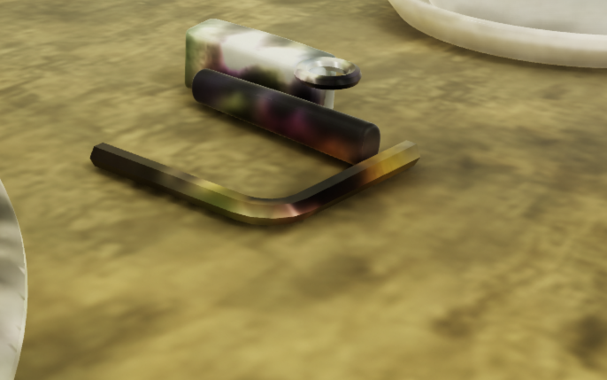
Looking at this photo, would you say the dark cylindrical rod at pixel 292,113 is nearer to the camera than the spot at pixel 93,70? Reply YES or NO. YES
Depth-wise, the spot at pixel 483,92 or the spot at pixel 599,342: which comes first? The spot at pixel 599,342
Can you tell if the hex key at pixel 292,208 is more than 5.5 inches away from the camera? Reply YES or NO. YES
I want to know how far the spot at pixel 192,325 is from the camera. About 8.4 inches
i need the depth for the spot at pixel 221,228 About 10.0 inches
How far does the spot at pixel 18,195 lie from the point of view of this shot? About 10.4 inches
